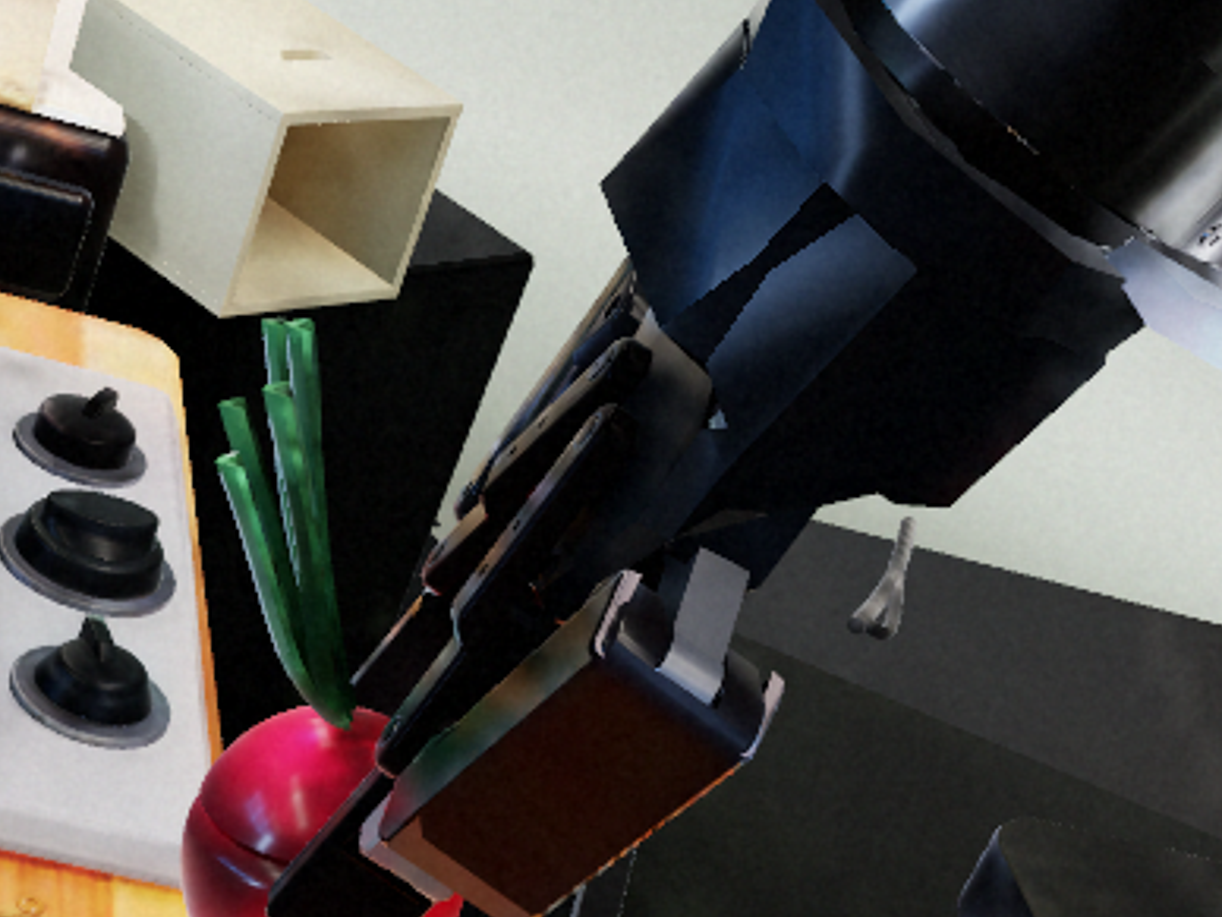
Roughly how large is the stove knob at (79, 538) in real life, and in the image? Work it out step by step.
Real size: about 4.7 cm
Endpoints: (22, 519), (163, 566)
Size in the image = sqrt((163 - 22)^2 + (566 - 519)^2) = 149 px
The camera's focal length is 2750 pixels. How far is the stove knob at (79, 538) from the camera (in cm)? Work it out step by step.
Depth = focal length * real size / size in the image = 2750 * 4.7 / 149 = 86.7 cm
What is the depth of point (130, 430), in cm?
94.8
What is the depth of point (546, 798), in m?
0.405
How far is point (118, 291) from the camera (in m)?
1.442
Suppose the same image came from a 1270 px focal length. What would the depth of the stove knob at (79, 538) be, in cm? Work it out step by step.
Depth = focal length * real size / size in the image = 1270 * 4.7 / 149 = 40.1 cm
